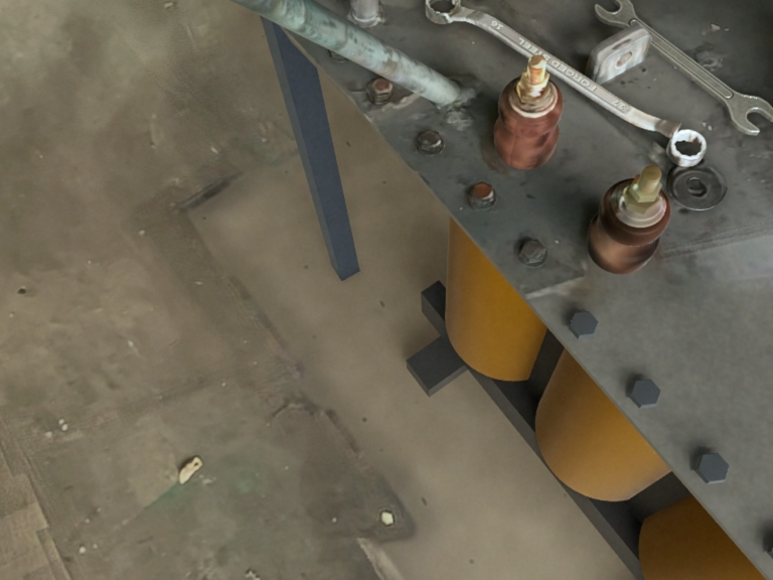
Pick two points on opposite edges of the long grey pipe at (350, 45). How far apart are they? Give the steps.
Physical span: about 2.2 cm
Edge pixels: (345, 57), (360, 27)
Apparent span = sqrt((360 - 345)^2 + (57 - 27)^2) = 34 px
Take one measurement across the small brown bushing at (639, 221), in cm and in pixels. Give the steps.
Physical span: about 4.6 cm
Edge pixels: (600, 203), (662, 233)
Apparent span = sqrt((662 - 600)^2 + (233 - 203)^2) = 69 px
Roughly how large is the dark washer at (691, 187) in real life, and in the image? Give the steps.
Physical span: about 4.4 cm
Edge pixels: (666, 187), (724, 187)
Apparent span = 724 - 666 = 58 px
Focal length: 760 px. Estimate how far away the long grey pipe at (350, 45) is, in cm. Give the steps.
Distance from the camera = focal length * physical span / apparent span = 760 * 2.2 / 34 = 49.2 cm
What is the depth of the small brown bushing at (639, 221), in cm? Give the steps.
Distance from the camera = focal length * physical span / apparent span = 760 * 4.6 / 69 = 50.7 cm
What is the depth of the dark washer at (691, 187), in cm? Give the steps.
Distance from the camera = focal length * physical span / apparent span = 760 * 4.4 / 58 = 57.7 cm
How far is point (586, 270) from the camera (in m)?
0.568
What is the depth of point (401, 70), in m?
0.555
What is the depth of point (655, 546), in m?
1.036
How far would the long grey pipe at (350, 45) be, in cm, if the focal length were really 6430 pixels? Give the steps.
Distance from the camera = focal length * physical span / apparent span = 6430 * 2.2 / 34 = 416.1 cm
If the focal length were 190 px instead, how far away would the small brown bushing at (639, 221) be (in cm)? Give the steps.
Distance from the camera = focal length * physical span / apparent span = 190 * 4.6 / 69 = 12.7 cm
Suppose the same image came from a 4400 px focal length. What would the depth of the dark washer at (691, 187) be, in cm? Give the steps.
Distance from the camera = focal length * physical span / apparent span = 4400 * 4.4 / 58 = 333.8 cm
